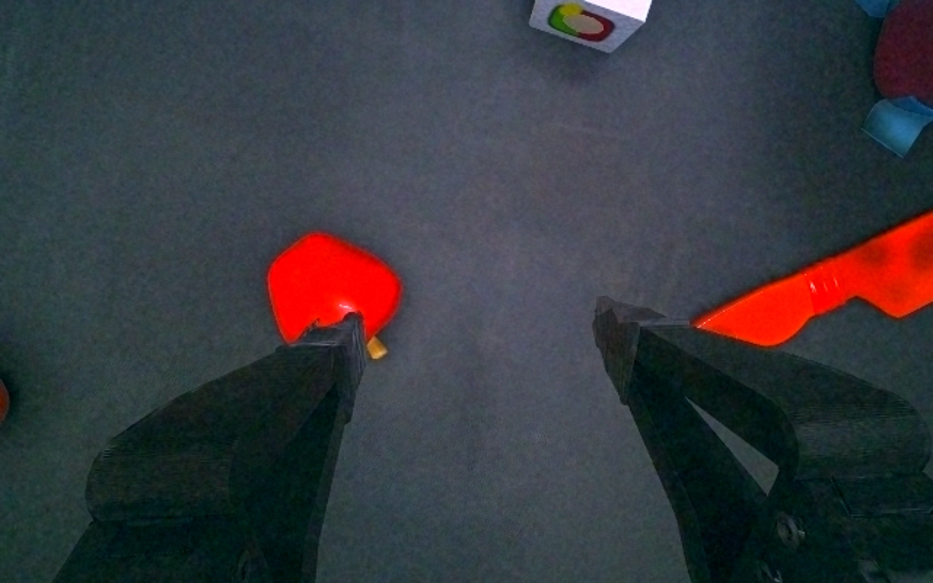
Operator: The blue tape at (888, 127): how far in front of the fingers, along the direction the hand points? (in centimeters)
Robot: 9.7
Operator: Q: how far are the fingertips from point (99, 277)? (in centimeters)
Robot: 17.6
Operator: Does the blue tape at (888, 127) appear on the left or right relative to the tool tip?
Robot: right
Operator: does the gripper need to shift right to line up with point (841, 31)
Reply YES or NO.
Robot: YES
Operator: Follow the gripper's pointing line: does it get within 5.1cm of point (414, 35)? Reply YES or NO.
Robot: NO
